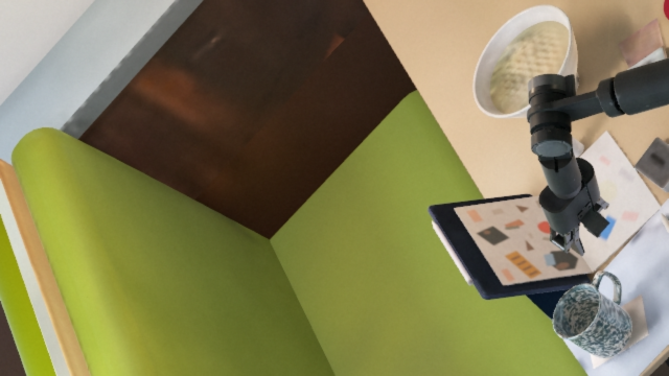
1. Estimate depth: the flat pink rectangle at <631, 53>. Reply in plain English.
In this image, the depth of the flat pink rectangle at <631, 53> is roughly 4.24 m.
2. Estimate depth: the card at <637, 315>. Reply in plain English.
In this image, the depth of the card at <637, 315> is roughly 3.95 m.
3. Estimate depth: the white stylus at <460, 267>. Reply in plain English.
In this image, the depth of the white stylus at <460, 267> is roughly 4.06 m.
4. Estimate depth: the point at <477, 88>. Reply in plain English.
In this image, the depth of the point at <477, 88> is roughly 4.32 m.
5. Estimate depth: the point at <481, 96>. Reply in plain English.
In this image, the depth of the point at <481, 96> is roughly 4.31 m.
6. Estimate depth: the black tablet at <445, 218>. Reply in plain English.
In this image, the depth of the black tablet at <445, 218> is roughly 4.16 m.
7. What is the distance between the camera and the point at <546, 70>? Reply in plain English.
The depth at the point at <546, 70> is 4.25 m.
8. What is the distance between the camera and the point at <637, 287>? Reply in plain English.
Relative to the camera, the point at <637, 287> sits at a depth of 3.98 m.
